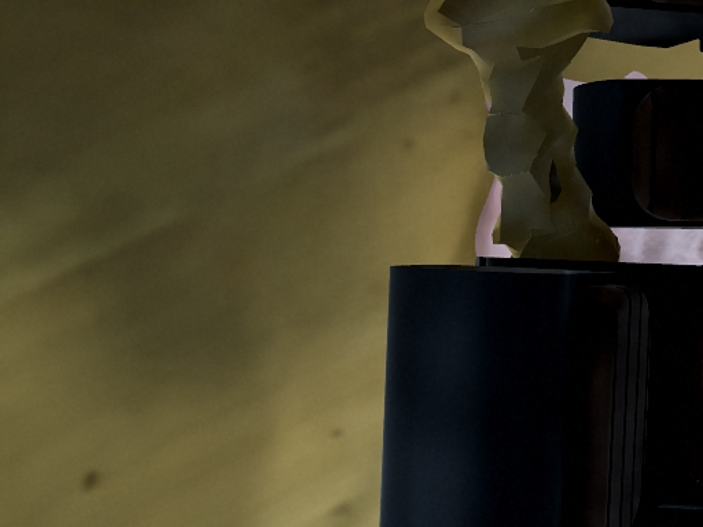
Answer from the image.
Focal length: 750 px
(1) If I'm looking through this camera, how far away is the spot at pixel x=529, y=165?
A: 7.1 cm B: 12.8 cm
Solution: A
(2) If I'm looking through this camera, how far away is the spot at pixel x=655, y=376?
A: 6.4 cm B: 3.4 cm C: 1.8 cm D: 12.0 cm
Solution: A
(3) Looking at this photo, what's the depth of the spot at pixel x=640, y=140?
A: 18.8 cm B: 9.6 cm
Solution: B
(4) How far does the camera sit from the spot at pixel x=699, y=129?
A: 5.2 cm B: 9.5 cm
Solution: B
